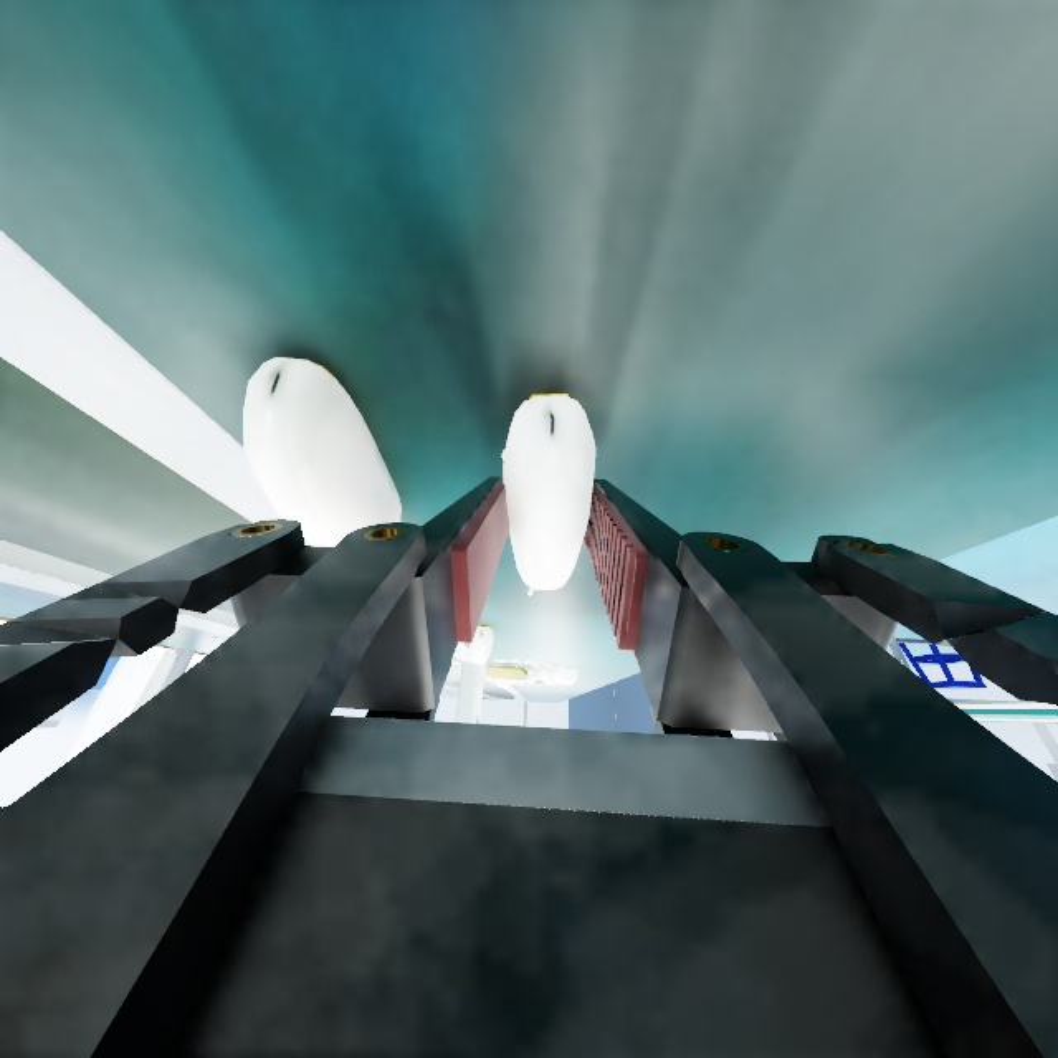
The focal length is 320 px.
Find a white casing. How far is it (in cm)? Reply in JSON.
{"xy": [551, 460], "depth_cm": 9.0}
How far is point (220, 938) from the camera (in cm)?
1.3
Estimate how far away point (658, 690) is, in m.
0.050
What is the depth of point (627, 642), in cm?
6.3
